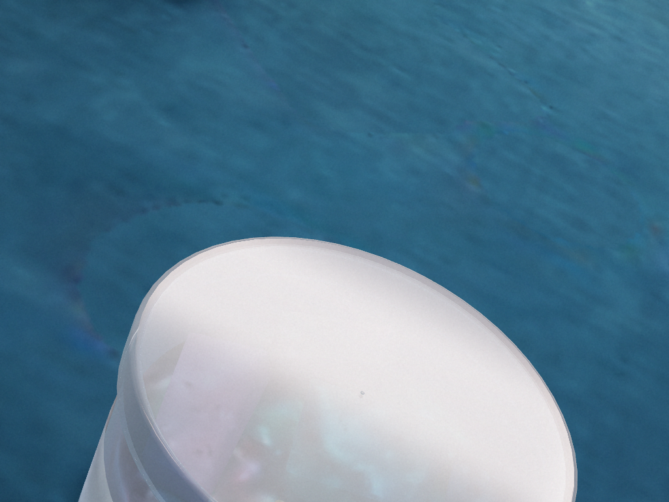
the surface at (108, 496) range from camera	0.278m.
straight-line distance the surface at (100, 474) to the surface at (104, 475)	0.003m.
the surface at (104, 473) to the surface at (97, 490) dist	0.006m.
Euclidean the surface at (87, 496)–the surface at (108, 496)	0.019m.
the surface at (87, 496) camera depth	0.295m.
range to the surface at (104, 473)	0.282m.
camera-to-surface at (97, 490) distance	0.286m.
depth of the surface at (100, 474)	0.285m.
